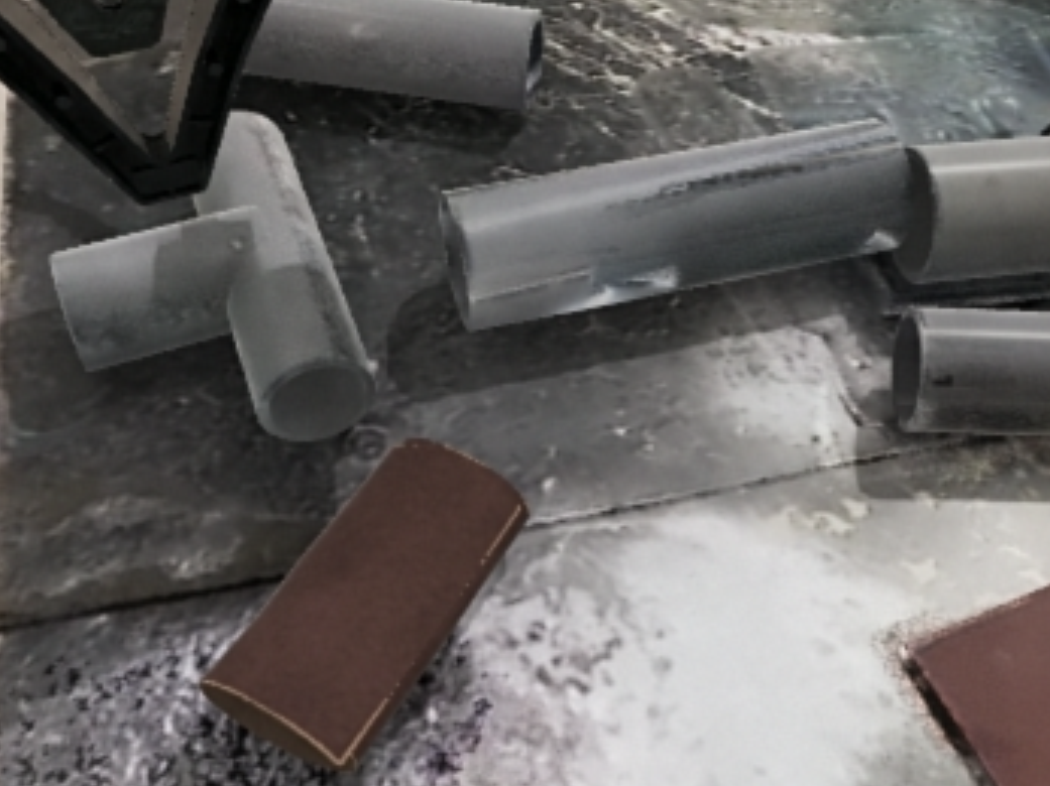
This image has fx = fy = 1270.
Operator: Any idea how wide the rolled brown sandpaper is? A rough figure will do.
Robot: About 3 centimetres across.
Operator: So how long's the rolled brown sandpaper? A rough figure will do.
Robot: Around 6 centimetres, longest side.
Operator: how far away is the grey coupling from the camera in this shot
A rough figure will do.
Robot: The grey coupling sits about 29 centimetres away.
